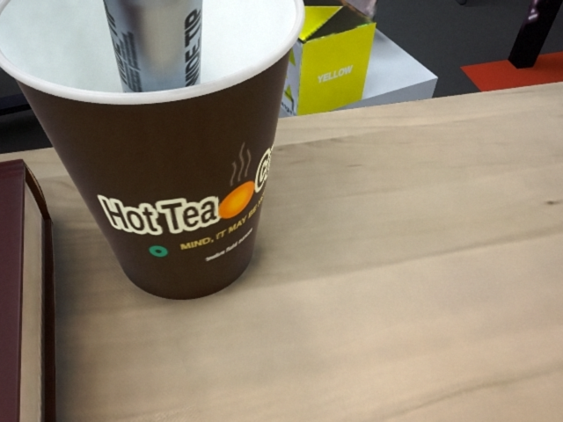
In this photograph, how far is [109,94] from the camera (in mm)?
115

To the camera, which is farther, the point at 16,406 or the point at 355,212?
the point at 355,212

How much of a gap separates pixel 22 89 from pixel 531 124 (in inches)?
10.38

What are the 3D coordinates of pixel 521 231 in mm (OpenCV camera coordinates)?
(109, 9, 237)

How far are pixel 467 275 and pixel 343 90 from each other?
533mm

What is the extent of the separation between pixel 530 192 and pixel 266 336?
0.152 meters

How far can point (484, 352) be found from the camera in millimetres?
195

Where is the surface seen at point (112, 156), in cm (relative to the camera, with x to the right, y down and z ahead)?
(-4.5, -1.5, 13.4)

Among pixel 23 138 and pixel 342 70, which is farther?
pixel 23 138

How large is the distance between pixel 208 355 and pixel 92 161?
88 millimetres

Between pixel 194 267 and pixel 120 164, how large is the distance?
0.196ft

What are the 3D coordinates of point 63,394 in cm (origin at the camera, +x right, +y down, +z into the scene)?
(-7.7, 6.5, 17.6)

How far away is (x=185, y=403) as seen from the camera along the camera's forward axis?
176 mm

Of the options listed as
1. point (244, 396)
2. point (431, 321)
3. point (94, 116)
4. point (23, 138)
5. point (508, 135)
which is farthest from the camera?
point (23, 138)

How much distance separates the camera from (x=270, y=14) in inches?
6.70

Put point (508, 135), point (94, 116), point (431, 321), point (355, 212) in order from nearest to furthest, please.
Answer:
point (94, 116), point (431, 321), point (355, 212), point (508, 135)

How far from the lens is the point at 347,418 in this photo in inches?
6.92

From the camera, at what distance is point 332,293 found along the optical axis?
21.0 cm

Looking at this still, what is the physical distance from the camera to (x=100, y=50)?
0.184 metres

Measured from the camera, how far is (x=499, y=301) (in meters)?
0.211

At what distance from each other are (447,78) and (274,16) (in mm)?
1891

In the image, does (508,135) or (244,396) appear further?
(508,135)

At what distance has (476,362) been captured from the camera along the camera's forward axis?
192 millimetres
